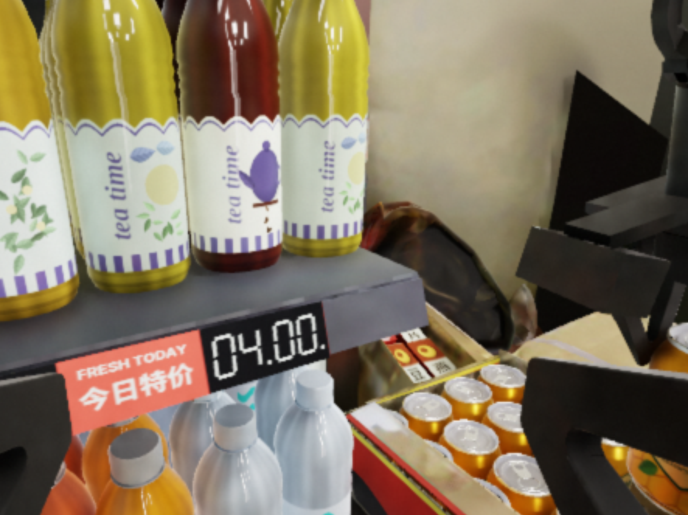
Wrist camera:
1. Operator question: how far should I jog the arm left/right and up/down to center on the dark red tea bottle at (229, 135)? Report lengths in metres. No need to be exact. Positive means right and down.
[-0.04, -0.05]
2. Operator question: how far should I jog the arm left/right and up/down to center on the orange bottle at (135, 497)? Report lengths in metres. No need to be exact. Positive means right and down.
[-0.10, 0.16]
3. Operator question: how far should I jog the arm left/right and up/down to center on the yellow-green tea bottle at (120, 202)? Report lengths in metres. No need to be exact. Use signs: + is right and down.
[-0.09, -0.02]
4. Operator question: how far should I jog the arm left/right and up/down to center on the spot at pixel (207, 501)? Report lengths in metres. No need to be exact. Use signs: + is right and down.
[-0.06, 0.19]
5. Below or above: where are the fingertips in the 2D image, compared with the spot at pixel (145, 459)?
above
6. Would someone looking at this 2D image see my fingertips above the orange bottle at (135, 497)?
yes
